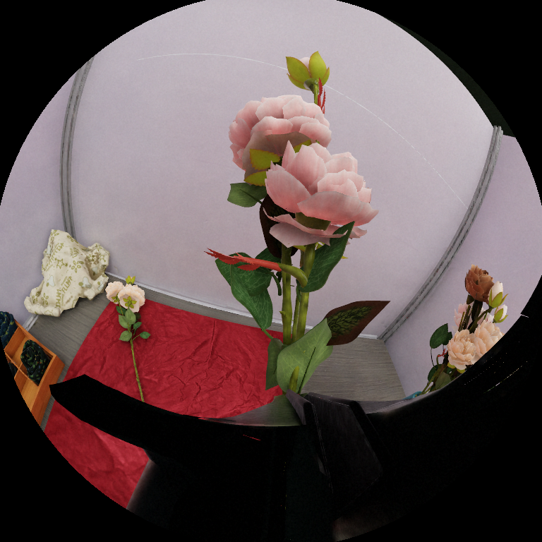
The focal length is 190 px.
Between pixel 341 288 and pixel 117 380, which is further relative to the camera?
pixel 341 288

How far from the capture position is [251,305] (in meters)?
0.09

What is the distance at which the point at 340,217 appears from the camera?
0.06 meters

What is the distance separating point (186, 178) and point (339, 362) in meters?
0.61

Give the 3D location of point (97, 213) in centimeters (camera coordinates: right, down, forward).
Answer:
(-48.9, -16.2, 36.8)

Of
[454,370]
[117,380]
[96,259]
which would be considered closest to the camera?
[454,370]

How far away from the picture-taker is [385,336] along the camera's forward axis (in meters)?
0.63

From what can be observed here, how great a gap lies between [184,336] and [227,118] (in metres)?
0.48

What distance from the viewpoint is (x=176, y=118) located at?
0.27 m

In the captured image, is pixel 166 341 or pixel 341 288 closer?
pixel 166 341

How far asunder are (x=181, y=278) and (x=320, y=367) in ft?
1.49

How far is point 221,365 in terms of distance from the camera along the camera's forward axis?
0.38 metres

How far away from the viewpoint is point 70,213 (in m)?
0.34

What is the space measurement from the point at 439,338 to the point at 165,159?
0.60m

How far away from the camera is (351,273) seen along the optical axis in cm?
49.1

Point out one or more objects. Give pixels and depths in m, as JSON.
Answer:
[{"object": "pale pink rose stem", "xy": [302, 195], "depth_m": 0.057}, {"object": "peach rose stem", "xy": [132, 300], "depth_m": 0.388}, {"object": "brown rose stem", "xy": [481, 288], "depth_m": 0.121}, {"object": "cream cloth", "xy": [70, 276], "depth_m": 0.301}]

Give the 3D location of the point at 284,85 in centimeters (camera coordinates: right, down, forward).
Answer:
(2.5, -35.4, 24.5)

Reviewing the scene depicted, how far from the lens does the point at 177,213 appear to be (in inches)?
15.41
